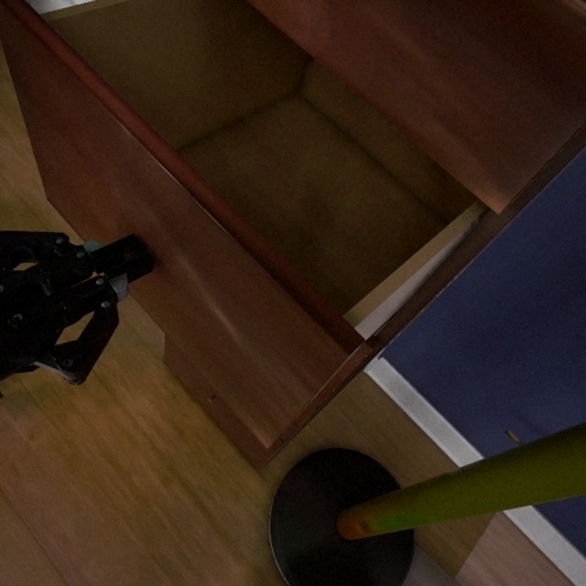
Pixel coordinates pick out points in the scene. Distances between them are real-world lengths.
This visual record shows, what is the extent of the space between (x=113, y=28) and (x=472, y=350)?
0.89 metres

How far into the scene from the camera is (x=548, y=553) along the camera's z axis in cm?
121.0

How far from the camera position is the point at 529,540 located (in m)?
1.23

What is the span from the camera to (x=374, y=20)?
0.32m

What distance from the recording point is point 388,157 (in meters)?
0.64

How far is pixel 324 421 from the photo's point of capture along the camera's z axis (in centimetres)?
125.5

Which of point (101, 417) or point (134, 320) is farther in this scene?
point (134, 320)

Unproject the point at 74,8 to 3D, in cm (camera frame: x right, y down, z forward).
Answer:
(-16.9, -22.0, 37.4)

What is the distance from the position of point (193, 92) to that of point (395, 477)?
1.05 meters

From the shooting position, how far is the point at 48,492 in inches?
40.67

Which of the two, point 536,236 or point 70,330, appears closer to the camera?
point 536,236

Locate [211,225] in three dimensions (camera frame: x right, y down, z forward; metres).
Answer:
(-0.048, -0.040, 0.285)

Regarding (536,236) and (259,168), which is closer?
(259,168)

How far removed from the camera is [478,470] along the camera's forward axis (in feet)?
2.00

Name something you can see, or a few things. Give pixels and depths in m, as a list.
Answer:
- green pole (344, 511): 1.057 m

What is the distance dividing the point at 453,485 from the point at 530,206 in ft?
1.45

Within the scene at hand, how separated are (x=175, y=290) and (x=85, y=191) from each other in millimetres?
122

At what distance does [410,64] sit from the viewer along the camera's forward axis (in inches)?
12.52
